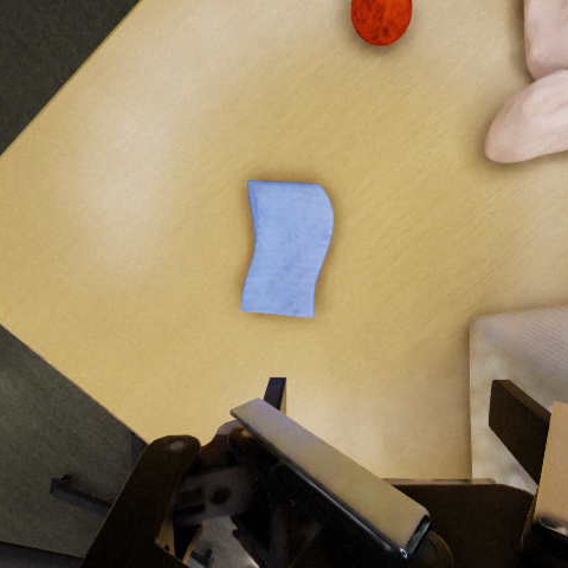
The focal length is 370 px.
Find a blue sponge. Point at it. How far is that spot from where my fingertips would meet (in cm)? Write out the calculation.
Where the fingertips would meet: at (384, 387), depth ≈ 16.8 cm
Blue sponge: at (291, 220), depth ≈ 29.5 cm
Forward = object depth - fingertip depth = 29.5 - 16.8 = 12.7 cm
Right of the fingertips ≈ -5.6 cm
Down from the fingertips ≈ -9.7 cm
Distance = sqrt(forward^2 + right^2 + down^2) = sqrt(12.7^2 + (-5.6)^2 + (-9.7)^2) = 16.9 cm
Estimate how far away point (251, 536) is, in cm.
9.8
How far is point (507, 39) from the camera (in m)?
0.290
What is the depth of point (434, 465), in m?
0.369
